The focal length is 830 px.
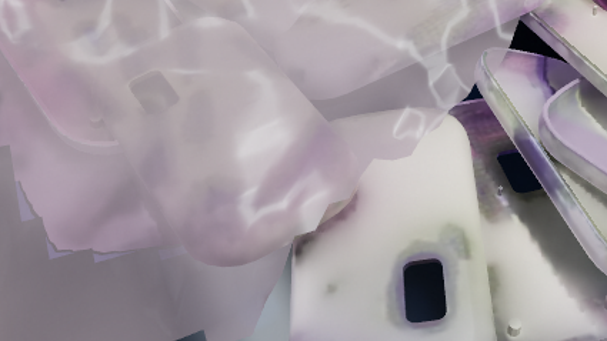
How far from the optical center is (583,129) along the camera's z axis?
0.221 metres

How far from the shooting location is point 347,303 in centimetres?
19.2

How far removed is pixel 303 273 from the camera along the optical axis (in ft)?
0.658

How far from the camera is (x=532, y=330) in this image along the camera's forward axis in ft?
0.631

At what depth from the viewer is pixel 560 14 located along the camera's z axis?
25.1 centimetres

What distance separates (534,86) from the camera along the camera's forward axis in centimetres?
24.0
